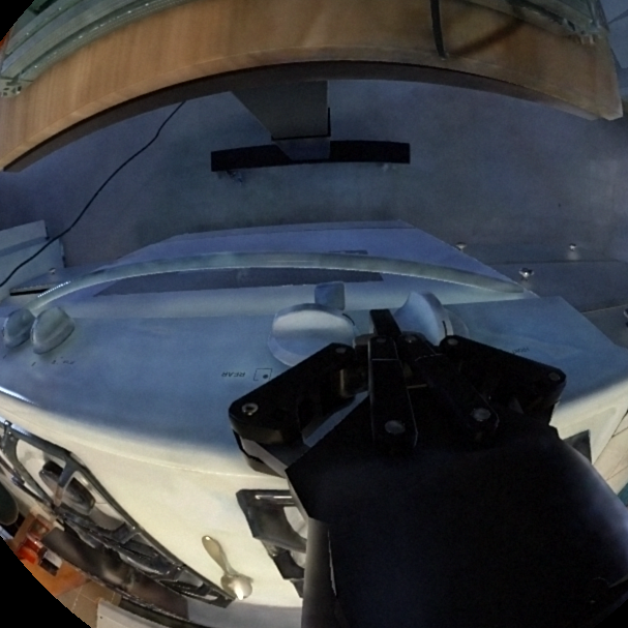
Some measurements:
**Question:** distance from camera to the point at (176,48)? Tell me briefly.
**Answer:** The point at (176,48) sits about 4.4 inches away.

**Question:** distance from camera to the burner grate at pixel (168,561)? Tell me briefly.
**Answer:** The burner grate at pixel (168,561) sits about 9.5 inches away.

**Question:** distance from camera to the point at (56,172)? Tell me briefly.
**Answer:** The point at (56,172) sits about 35.0 inches away.

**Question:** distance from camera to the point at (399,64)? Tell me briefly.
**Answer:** The point at (399,64) sits about 5.0 inches away.

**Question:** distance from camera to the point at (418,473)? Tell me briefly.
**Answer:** The point at (418,473) sits about 2.4 inches away.

